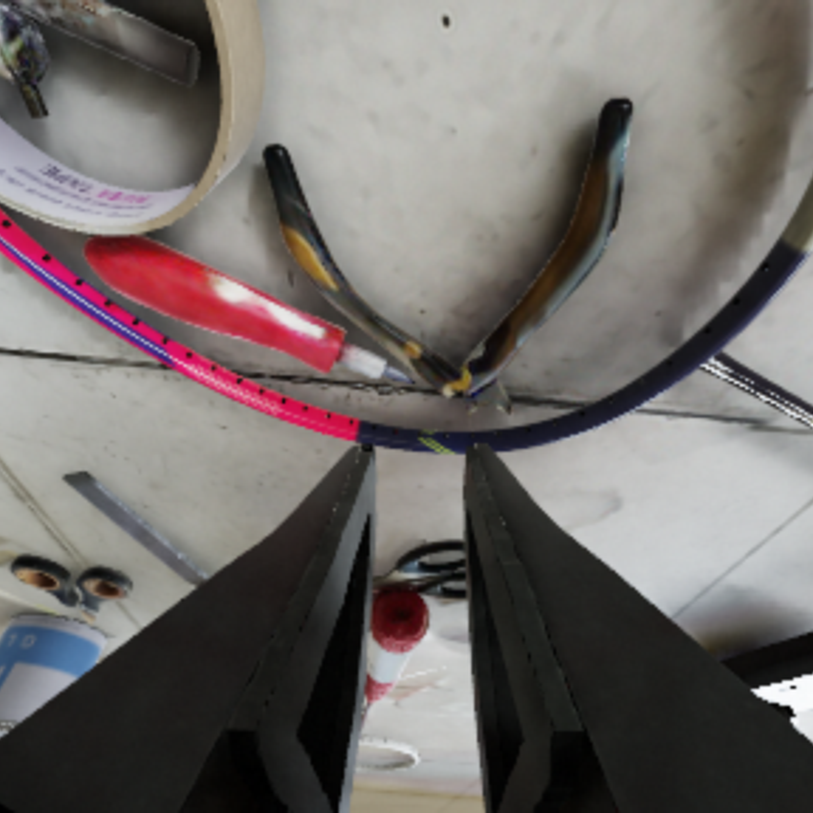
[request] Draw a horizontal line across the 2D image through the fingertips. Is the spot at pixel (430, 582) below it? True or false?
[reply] True.
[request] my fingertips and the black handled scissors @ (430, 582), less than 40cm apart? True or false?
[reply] true
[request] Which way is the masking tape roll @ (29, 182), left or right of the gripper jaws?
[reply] Left, that's it.
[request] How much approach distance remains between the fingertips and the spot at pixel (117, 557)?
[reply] I'd say 9.4cm.
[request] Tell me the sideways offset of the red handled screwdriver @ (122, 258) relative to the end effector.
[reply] I'd say 8.5cm left.
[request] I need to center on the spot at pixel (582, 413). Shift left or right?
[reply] Right, as far as I can tell.
